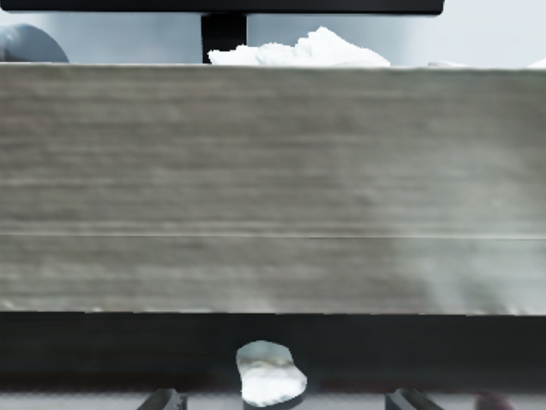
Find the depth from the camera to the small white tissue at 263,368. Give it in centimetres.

Approximately 12.7 centimetres

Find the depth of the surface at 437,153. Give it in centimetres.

Approximately 9.0 centimetres

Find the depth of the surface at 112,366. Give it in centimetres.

Approximately 14.3 centimetres

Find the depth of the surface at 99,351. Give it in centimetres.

Approximately 15.3 centimetres

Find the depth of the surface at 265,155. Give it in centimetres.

Approximately 8.8 centimetres

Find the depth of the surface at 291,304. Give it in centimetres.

Approximately 9.7 centimetres

